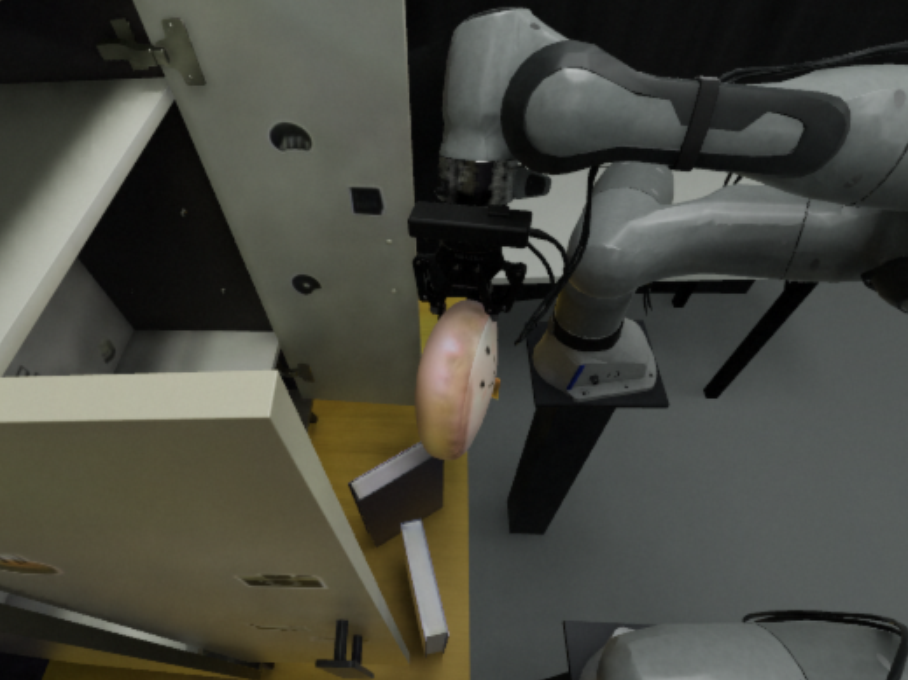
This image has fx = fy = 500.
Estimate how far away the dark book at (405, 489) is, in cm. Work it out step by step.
Physical size ≈ 16.7 cm
Endpoints: (360, 516), (444, 468)
Apparent size = √((444 - 360)² + (516 - 468)²) = 97 px
Distance = focal length × physical size / apparent size = 500 × 16.7 / 97 = 86.1 cm
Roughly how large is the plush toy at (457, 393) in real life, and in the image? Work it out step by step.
Physical size ≈ 19.9 cm
Endpoints: (457, 302), (457, 457)
Apparent size = 457 - 302 = 155 px
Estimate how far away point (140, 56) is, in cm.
50.3
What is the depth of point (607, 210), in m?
0.64
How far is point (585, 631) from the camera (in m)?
0.71
